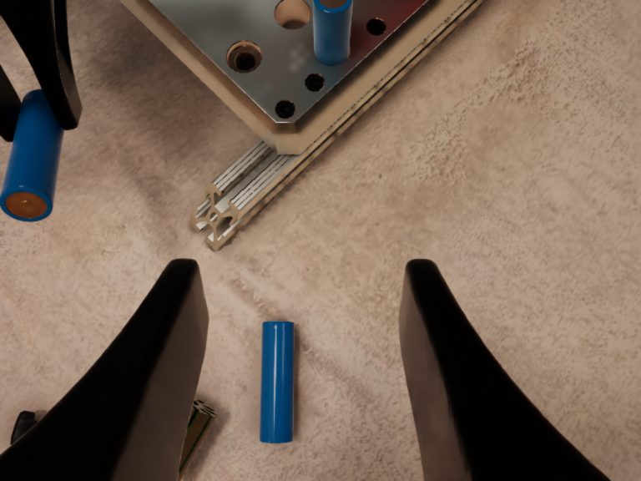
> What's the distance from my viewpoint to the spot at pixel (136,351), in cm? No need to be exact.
10 cm
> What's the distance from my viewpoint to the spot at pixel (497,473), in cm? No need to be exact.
7 cm
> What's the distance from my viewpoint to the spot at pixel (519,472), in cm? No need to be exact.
7 cm
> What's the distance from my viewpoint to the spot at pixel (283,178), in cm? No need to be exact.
34 cm
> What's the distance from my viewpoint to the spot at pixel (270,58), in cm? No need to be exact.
30 cm
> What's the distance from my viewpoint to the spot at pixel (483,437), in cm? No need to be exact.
8 cm
